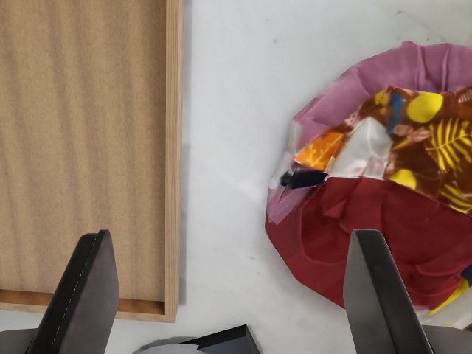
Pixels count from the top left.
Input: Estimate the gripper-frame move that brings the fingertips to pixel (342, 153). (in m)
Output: Move the gripper 0.078 metres right, 0.082 metres down and 0.216 metres forward.
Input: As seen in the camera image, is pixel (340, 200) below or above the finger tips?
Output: In the camera image, pixel (340, 200) is above the finger tips.
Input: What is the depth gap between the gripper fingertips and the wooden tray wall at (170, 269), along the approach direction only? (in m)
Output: That'd be 0.200 metres.
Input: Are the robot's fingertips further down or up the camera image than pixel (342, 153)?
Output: The robot's fingertips are further down in the camera image.
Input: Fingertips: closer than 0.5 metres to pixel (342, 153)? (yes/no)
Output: yes
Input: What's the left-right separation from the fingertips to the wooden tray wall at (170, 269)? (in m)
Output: Should be 0.050 metres left.
